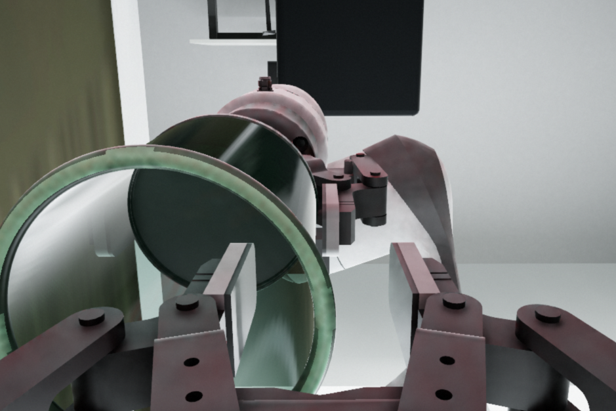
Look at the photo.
Q: move needed by the fingertips to reach the spot at (343, 183), gripper frame
A: Right by 0.9 centimetres / up by 0.7 centimetres / forward by 8.8 centimetres
Q: How far does the spot at (435, 201) sit to either side of the jaws?
1) left by 9.2 centimetres 2) right by 9.2 centimetres
A: 2
Q: From the jaws, how far left or right is the spot at (182, 201)?
1) left by 6.0 centimetres 2) right by 6.0 centimetres
A: 1
